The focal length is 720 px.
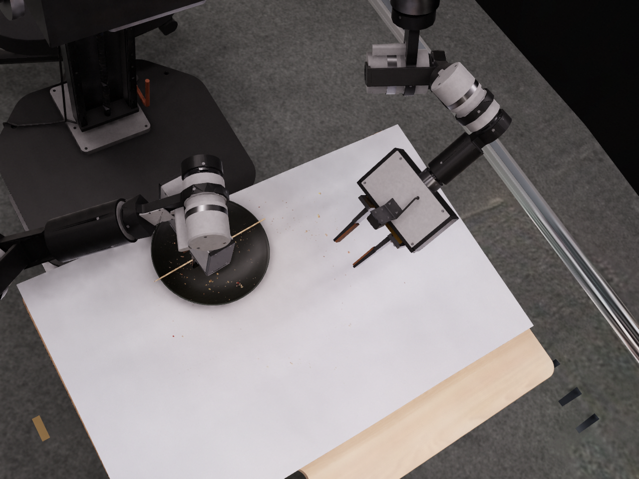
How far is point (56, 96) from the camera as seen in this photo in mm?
1671

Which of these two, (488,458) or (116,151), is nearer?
(116,151)

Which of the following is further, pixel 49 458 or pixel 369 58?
pixel 49 458

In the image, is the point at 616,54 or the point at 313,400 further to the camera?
the point at 616,54

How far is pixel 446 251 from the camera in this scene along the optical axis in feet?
4.58

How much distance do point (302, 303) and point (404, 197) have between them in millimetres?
311

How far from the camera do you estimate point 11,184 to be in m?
1.58

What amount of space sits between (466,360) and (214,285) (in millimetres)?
476

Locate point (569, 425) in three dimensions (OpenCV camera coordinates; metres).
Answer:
(0.687, 0.511, 1.967)

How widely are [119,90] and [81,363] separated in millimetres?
712

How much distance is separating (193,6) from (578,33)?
5.228ft

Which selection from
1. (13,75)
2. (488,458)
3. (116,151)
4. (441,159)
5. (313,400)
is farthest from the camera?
(13,75)

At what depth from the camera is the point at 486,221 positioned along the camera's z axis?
2186mm

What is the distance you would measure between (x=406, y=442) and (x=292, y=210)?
0.47 meters

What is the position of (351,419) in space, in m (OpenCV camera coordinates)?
(0.054, 0.307, 1.222)

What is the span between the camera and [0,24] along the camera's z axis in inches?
61.81

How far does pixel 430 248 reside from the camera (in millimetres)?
1391

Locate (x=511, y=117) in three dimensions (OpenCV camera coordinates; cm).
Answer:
(63.7, -40.7, 237.6)

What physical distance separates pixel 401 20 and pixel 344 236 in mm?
395

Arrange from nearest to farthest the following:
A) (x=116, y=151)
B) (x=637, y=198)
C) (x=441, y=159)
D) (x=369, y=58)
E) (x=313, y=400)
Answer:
(x=441, y=159), (x=313, y=400), (x=369, y=58), (x=116, y=151), (x=637, y=198)

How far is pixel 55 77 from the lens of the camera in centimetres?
208.7

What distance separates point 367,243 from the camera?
136.8cm

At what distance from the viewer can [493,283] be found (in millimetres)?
1388
